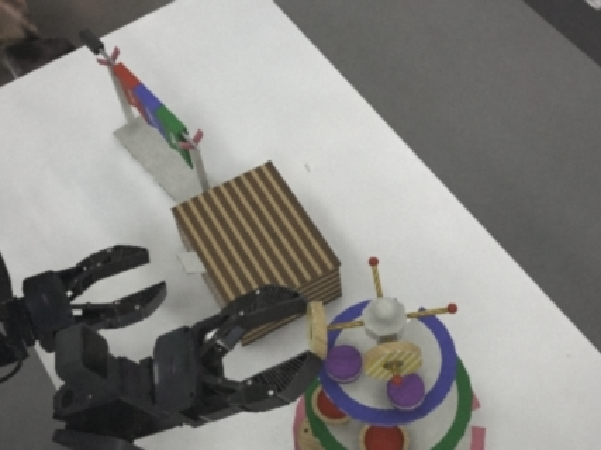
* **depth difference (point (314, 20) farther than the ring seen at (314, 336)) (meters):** 1.77
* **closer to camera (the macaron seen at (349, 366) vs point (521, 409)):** macaron seen at (349, 366)
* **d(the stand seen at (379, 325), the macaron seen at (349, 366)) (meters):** 0.08
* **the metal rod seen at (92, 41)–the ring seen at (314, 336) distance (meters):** 0.70
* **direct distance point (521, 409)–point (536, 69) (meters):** 1.48
